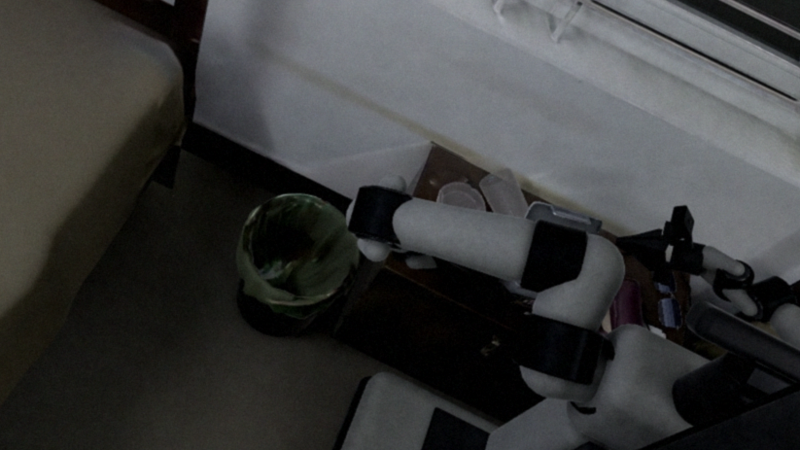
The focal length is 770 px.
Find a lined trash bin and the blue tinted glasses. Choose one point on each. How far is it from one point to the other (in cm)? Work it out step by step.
Lined trash bin: pixel (302, 266), depth ≈ 174.3 cm
Blue tinted glasses: pixel (669, 313), depth ≈ 150.4 cm
Gap across the image ≈ 73.8 cm
Depth gap = 174.3 - 150.4 = 23.9 cm
Straight-line distance = √(gap across the image² + depth gap²) = √(73.8² + 23.9²) = 77.6 cm
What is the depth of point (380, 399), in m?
1.522
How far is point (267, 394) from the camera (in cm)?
165.7
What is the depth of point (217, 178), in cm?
190.6
